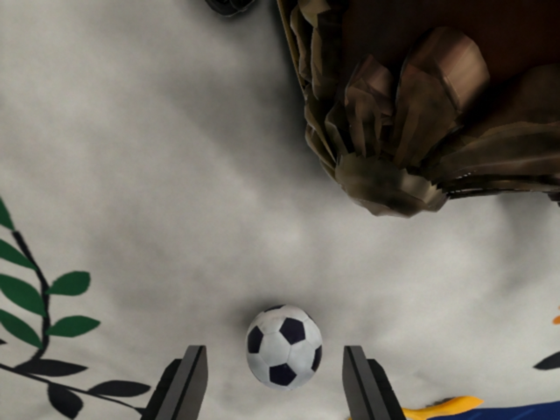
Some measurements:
Give me the depth of the yellow toy magnifying glass near (454, 406). Report lengths in centimetres. Use a full sentence. -> The depth of the yellow toy magnifying glass near (454, 406) is 18.7 cm.
Report the point-to-point distance between the small soccer ball near (282, 329) and the yellow toy magnifying glass near (454, 406). Report lengths in centimetres. Use a full sentence. -> The straight-line distance between the small soccer ball near (282, 329) and the yellow toy magnifying glass near (454, 406) is 15.3 cm.
What's the depth to the small soccer ball near (282, 329)? Report lengths in centimetres. Use a full sentence. -> From the lens, the small soccer ball near (282, 329) is about 12.0 cm away.
Estimate the distance between the camera and the spot at pixel (436, 419). Report lengths in centimetres. Use a full sentence. -> The spot at pixel (436, 419) appears at a camera distance of 20.7 cm.
Depth check: which is nearer the camera, the spot at pixel (360, 192) or the spot at pixel (465, 307)? Use a full sentence. -> Of the spot at pixel (360, 192) and the spot at pixel (465, 307), the one in front from the camera's view is the spot at pixel (360, 192).
What is the direct line distance between the spot at pixel (118, 155) and the spot at pixel (298, 193)? Report lengths in centimetres. Use a full sentence. -> The segment joining the spot at pixel (118, 155) and the spot at pixel (298, 193) has a length of 6.6 cm.
So how far is the spot at pixel (360, 192) from the spot at pixel (350, 388)? Report lengths in centimetres. Use a full sentence. -> From the spot at pixel (360, 192) to the spot at pixel (350, 388) it is 9.3 cm.
